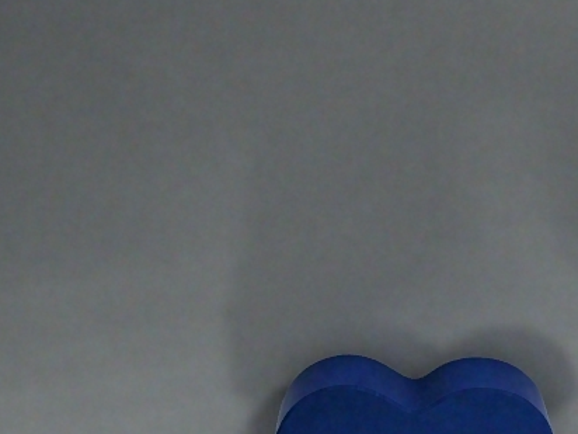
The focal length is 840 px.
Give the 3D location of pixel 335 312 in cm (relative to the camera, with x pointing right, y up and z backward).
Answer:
(0.7, -1.3, -11.6)

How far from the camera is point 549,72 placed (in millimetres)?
99

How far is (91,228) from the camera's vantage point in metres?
0.11

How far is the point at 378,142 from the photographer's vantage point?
10.5 centimetres

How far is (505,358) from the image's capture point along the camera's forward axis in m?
0.12

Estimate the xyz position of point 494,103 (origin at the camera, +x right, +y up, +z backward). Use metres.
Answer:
(0.025, 0.014, -0.102)

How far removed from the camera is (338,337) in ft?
0.38

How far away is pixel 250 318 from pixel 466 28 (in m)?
0.05

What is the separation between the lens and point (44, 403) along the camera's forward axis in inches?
4.99

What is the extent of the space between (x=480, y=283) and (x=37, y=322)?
6.2 cm

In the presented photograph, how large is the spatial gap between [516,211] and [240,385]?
47 mm

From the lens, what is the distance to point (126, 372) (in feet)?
0.40

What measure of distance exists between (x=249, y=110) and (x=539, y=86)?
36 mm

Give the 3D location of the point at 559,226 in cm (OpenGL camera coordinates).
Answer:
(3.5, -0.1, -10.7)

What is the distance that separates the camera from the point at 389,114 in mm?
104

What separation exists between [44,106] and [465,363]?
0.07m

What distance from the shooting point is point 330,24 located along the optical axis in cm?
10.0
